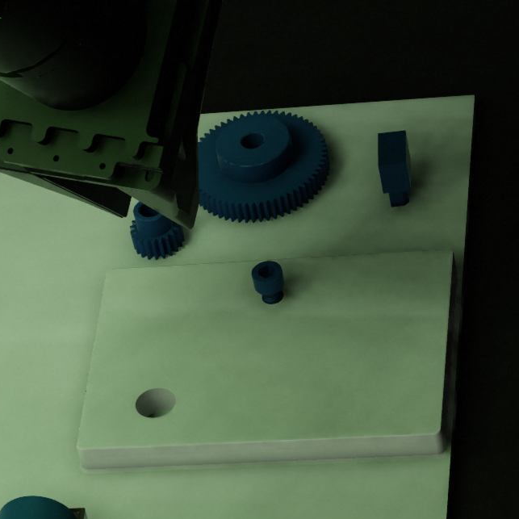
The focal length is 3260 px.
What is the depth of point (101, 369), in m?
1.367
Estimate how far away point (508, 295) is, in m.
1.373
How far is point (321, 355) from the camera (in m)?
1.344
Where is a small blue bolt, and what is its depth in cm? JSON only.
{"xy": [269, 290], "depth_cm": 136.4}
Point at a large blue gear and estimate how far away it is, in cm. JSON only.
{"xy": [266, 157], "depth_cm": 142.5}
